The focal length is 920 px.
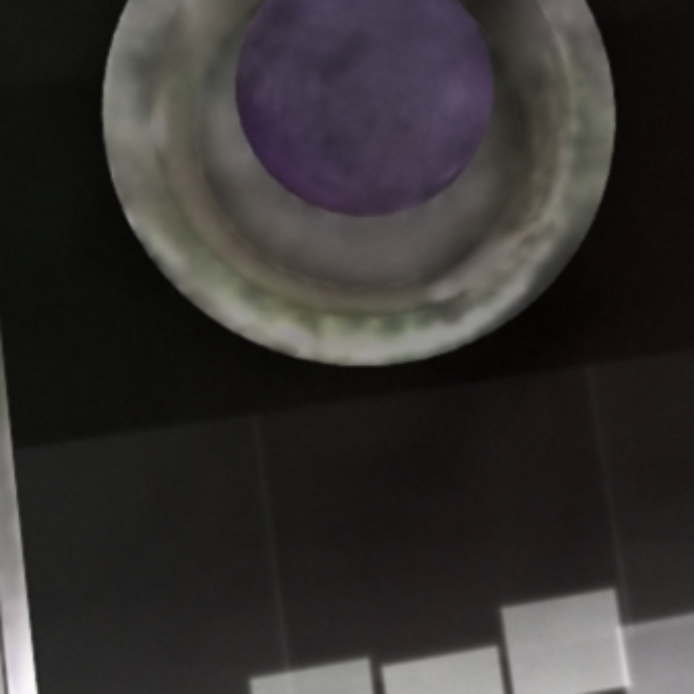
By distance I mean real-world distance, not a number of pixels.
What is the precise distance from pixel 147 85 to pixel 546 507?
19.4 cm

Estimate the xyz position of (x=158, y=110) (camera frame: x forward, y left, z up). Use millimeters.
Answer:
(286, 59, 74)

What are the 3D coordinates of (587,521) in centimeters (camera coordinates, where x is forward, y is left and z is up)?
(32.6, -8.4, -6.0)

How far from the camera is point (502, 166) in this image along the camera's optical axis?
0.313 m

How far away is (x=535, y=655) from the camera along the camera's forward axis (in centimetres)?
32.5

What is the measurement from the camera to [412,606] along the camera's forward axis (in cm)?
32.2

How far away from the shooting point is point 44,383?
0.316m

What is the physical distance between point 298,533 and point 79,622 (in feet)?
0.250

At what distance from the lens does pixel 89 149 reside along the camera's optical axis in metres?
0.317

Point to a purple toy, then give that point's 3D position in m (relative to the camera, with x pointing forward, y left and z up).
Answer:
(360, 75), at (0.254, -0.004, 0.076)

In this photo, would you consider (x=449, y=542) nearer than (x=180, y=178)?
No

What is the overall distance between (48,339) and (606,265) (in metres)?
0.195

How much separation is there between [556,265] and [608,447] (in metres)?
0.076

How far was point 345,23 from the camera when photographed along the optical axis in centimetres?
25.5

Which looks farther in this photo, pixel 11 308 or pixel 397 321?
pixel 11 308

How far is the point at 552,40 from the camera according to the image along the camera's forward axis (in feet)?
0.954

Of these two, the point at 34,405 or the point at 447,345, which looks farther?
the point at 34,405

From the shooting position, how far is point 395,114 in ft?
0.843
